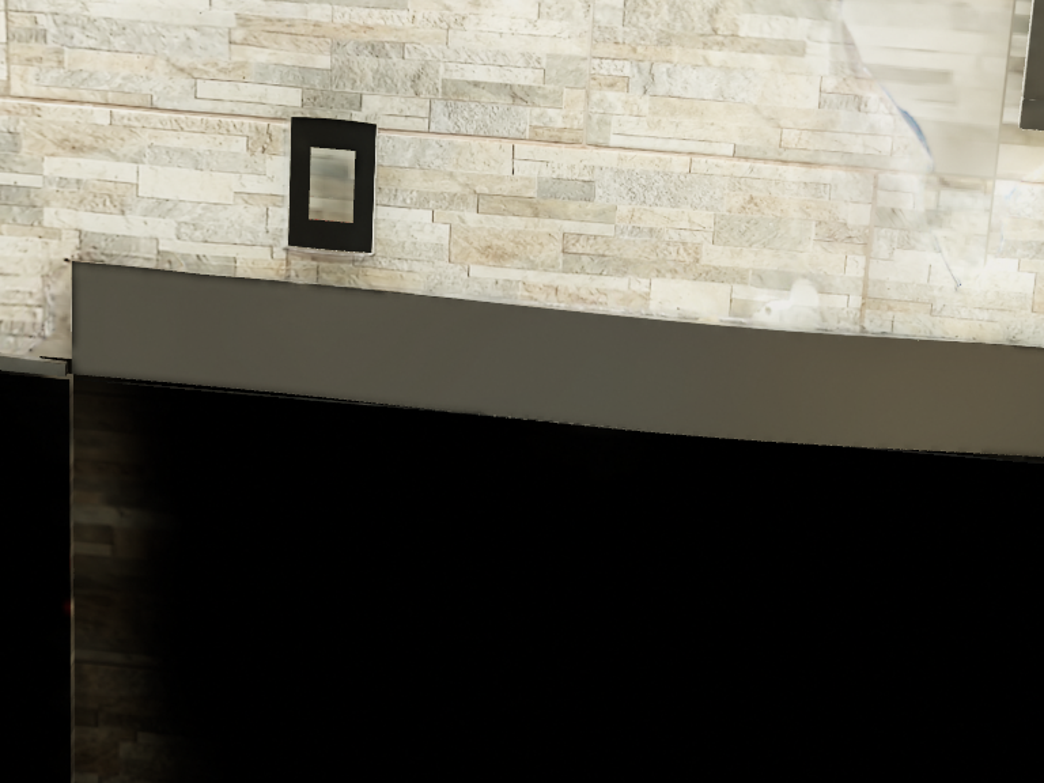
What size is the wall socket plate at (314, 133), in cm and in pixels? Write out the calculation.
True span ≈ 13.2 cm
Edge pixels: (329, 249), (334, 118)
Span in the image = √((334 - 329)² + (249 - 118)²) = 131 px
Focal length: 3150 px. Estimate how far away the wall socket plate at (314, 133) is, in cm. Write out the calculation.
Depth = focal length · true span / span in the image = 3150 · 13.2 / 131 = 317.4 cm
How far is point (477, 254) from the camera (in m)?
3.04
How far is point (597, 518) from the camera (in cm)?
312.7
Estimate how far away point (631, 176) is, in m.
2.99
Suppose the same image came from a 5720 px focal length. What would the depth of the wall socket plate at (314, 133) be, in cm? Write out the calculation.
Depth = focal length · true span / span in the image = 5720 · 13.2 / 131 = 576.4 cm
